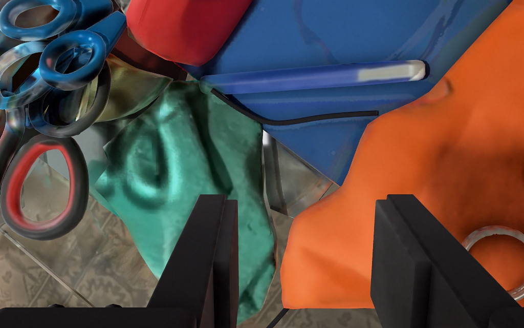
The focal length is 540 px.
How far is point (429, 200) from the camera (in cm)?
27.2
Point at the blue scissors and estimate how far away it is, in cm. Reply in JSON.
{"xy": [100, 39], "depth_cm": 25.8}
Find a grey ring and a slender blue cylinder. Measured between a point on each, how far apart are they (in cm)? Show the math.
Grey ring: at (509, 233), depth ≈ 24.7 cm
Slender blue cylinder: at (347, 75), depth ≈ 30.8 cm
Offset in the image plane ≈ 10.5 cm
Depth offset = 30.8 − 24.7 = 6.1 cm
Distance = √(offset in the image plane² + depth offset²) = √(10.5² + 6.1²) = 12.1 cm
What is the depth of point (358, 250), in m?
0.294
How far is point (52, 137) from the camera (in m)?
0.264
